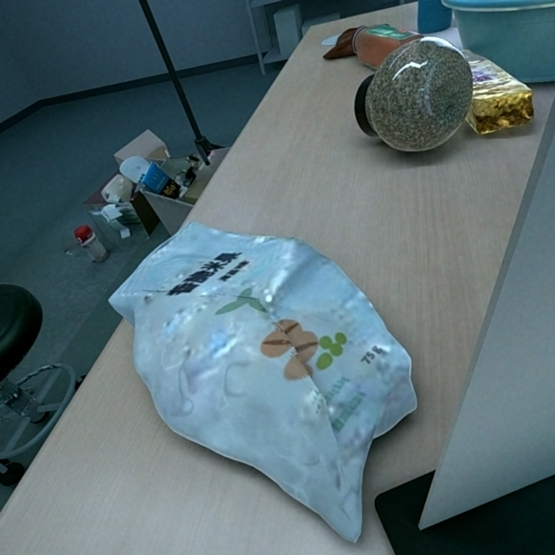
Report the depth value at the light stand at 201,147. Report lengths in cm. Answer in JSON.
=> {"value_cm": 153.8}
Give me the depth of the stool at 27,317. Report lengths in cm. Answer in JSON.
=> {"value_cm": 75.2}
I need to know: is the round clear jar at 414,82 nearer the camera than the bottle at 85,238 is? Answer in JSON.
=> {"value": true}
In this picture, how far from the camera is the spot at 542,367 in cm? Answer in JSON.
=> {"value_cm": 6.8}
